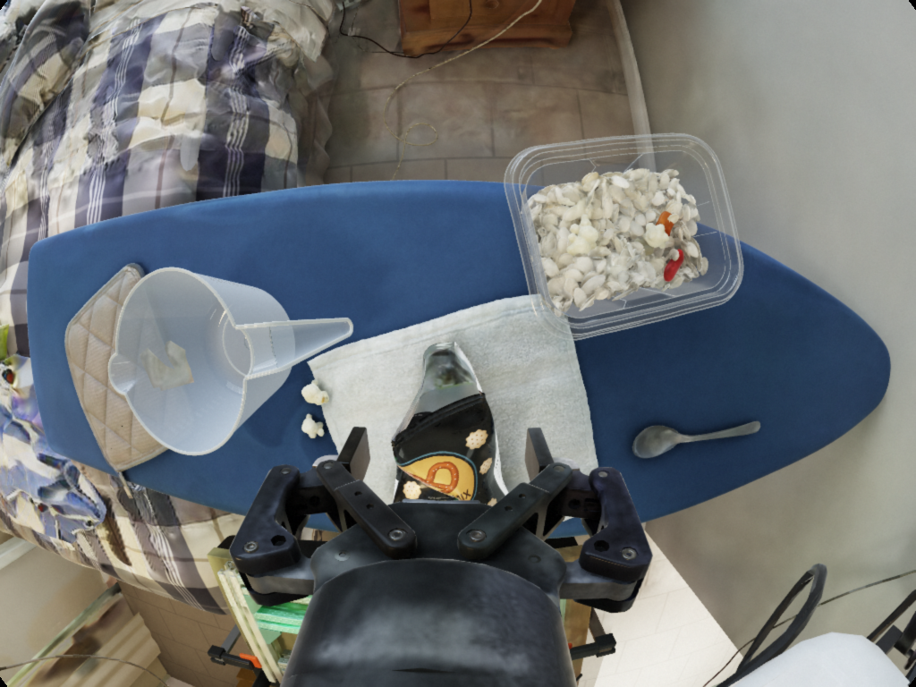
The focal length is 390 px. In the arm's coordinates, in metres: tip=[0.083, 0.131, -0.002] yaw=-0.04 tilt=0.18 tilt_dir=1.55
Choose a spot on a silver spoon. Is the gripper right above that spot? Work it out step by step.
Silver spoon: pixel (649, 440)
Spot straight below the gripper: (449, 416)
Offset right in the image ≈ 0.193 m
Offset up in the image ≈ -0.056 m
Image right, in the arm's axes = (cos(yaw), sin(yaw)) = (cos(-0.04), sin(-0.04)) = (0.999, -0.040)
Image up, in the arm's axes = (-sin(yaw), cos(yaw)) = (0.040, 0.999)
Move = offset right × image right + offset up × image up = 0.193 × (0.999, -0.040) + (-0.056) × (0.040, 0.999) = (0.191, -0.064) m
Goal = tip + move = (0.083, 0.131) + (0.191, -0.064) = (0.274, 0.067) m
Distance to move = √(0.191² + (-0.064)²) = 0.201 m
Lined up (within 0.02 m)? 0.201 ≥ 0.02, so no
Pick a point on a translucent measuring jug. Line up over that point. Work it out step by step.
Translucent measuring jug: pixel (207, 366)
Spot straight below the gripper: (449, 416)
Offset right in the image ≈ -0.240 m
Offset up in the image ≈ 0.017 m
Image right, in the arm's axes = (cos(yaw), sin(yaw)) = (cos(-0.04), sin(-0.04)) = (0.999, -0.040)
Image up, in the arm's axes = (-sin(yaw), cos(yaw)) = (0.040, 0.999)
Move = offset right × image right + offset up × image up = -0.240 × (0.999, -0.040) + 0.017 × (0.040, 0.999) = (-0.239, 0.027) m
Goal = tip + move = (0.083, 0.131) + (-0.239, 0.027) = (-0.156, 0.158) m
Distance to move = √((-0.239)² + 0.027²) = 0.241 m
Lined up before moving (within 0.02 m)? 0.241 ≥ 0.02, so no
